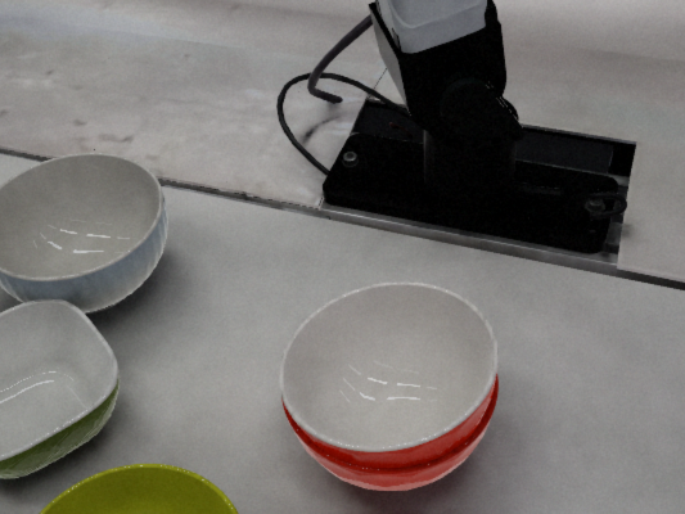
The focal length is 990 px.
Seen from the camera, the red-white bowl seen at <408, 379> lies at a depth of five hundred fifty-four millimetres.
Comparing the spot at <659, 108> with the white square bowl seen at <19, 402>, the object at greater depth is the spot at <659, 108>.
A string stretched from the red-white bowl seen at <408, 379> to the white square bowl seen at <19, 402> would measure two hundred thirty-three millimetres.
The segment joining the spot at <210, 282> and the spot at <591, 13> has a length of four hundred seventeen millimetres.
